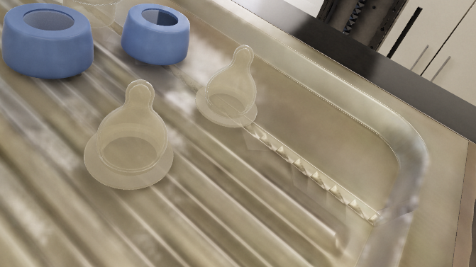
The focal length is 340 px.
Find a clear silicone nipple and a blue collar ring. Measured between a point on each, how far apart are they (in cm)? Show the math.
Clear silicone nipple: at (233, 107), depth: about 18.6 cm
Blue collar ring: at (154, 43), depth: about 20.8 cm
Offset in the image plane: about 6.3 cm
Depth offset = 20.8 - 18.6 = 2.2 cm
Straight-line distance = sqrt(offset in the image plane^2 + depth offset^2) = sqrt(6.3^2 + 2.2^2) = 6.7 cm
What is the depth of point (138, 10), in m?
0.218
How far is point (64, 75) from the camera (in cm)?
18.0
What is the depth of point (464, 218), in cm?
16.3
